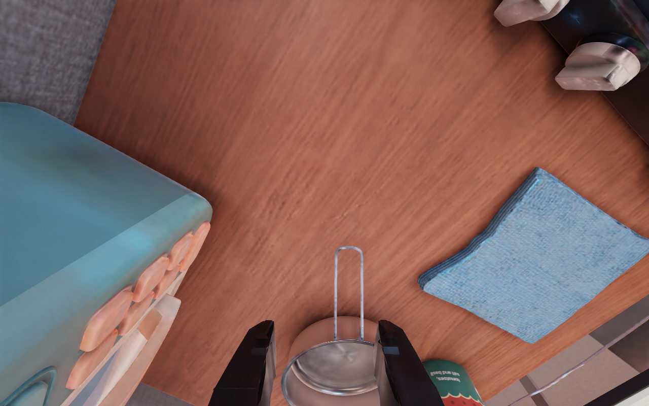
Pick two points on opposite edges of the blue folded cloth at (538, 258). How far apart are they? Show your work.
True size ≈ 10.4 cm
Edges: (478, 316), (595, 206)
Apparent size = √((595 - 478)² + (316 - 206)²) = 161 px
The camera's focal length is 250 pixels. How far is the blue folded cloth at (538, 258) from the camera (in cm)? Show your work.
Distance = focal length · true size / apparent size = 250 · 10.4 / 161 = 16.1 cm
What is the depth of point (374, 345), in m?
0.12
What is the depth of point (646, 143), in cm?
15.2
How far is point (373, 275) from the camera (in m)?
0.19
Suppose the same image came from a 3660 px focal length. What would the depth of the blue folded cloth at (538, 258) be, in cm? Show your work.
Distance = focal length · true size / apparent size = 3660 · 10.4 / 161 = 236.4 cm
